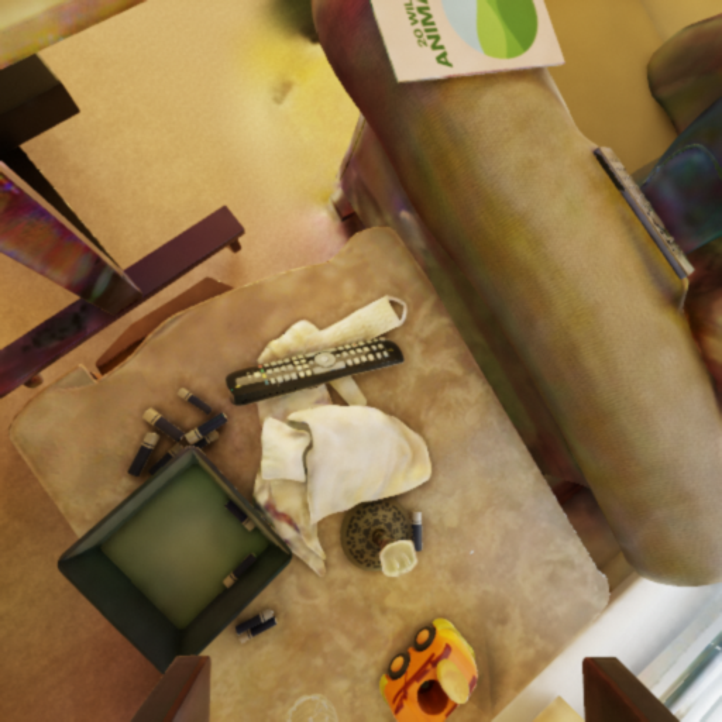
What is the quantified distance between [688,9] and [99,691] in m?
2.006

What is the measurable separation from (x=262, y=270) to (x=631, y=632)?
3.495 ft

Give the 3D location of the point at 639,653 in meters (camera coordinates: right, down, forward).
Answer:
(0.448, 0.471, 0.677)

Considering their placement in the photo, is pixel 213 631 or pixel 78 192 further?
pixel 78 192

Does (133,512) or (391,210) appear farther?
(391,210)

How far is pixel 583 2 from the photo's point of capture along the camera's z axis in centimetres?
85.6

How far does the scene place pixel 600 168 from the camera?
1.653 feet

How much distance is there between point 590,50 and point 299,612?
1.112 m

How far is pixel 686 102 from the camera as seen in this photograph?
0.824m

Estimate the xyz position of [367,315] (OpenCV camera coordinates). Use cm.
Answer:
(0.9, -6.1, 56.4)

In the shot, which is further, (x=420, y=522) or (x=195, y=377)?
(x=420, y=522)

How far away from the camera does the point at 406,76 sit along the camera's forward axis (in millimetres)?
449

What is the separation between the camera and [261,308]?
21.18 inches

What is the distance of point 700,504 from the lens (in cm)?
50.5

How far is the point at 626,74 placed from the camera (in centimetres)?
85.0

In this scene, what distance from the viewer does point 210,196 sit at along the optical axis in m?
1.101

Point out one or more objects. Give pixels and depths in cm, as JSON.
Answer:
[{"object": "white cloth", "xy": [387, 457], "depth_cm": 52.7}, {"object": "black remote control", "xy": [380, 357], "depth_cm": 52.6}, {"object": "small cream cloth", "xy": [371, 325], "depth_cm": 56.4}, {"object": "dark green tray", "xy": [175, 601], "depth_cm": 48.2}, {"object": "orange toy car", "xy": [444, 650], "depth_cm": 50.0}]

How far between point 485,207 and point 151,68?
109.1cm
